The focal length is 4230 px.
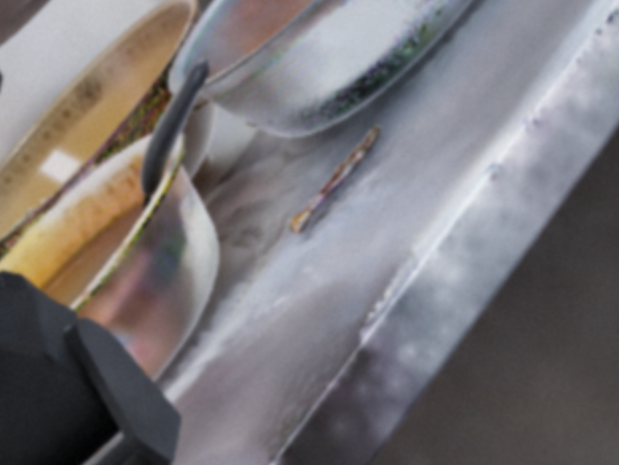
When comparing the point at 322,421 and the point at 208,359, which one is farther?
the point at 208,359

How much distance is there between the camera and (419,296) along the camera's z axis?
6.406ft

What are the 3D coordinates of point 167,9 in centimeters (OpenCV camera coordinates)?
(-8.2, -13.0, 246.3)

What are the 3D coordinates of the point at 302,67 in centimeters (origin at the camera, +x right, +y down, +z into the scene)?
(-0.4, -8.6, 221.0)

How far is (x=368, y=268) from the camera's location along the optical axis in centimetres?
201.4

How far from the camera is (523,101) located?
2.02m

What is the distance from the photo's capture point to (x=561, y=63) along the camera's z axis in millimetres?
2017

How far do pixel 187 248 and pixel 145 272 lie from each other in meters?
0.04

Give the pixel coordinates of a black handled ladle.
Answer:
(161, 153)

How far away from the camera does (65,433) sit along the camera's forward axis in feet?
5.69

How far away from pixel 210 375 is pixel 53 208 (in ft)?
0.83

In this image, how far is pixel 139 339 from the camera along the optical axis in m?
2.13

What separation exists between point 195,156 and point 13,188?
16.9 centimetres

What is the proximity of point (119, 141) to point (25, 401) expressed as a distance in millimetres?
610

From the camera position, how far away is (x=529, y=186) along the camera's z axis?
78.28 inches

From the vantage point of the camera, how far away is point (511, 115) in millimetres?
2018

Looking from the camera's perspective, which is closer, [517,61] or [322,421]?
[322,421]
